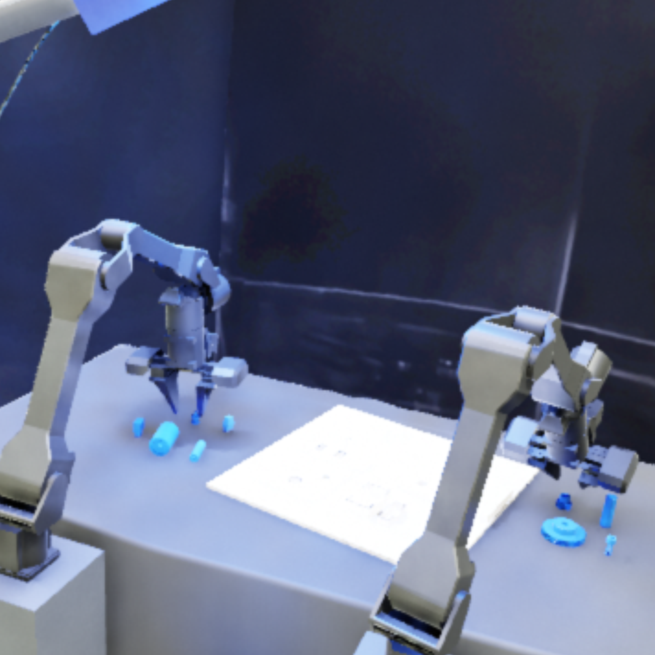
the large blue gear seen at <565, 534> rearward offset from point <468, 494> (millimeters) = 337
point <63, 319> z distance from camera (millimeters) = 1076
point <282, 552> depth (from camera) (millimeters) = 1152
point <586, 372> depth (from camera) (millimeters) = 1104
